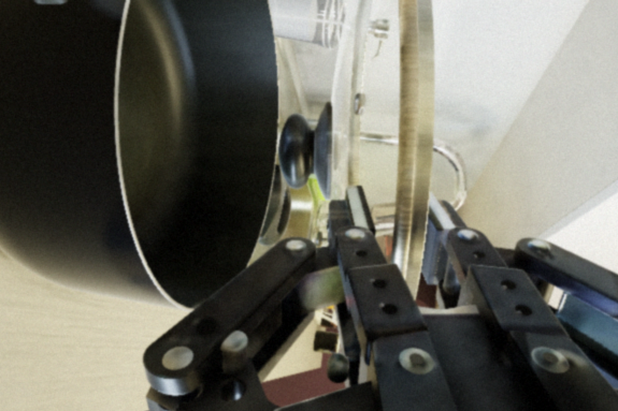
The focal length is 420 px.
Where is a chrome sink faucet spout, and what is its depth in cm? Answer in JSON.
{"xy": [457, 205], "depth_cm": 87.3}
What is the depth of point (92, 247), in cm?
19.4
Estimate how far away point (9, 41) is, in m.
0.171
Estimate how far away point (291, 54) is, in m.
0.849
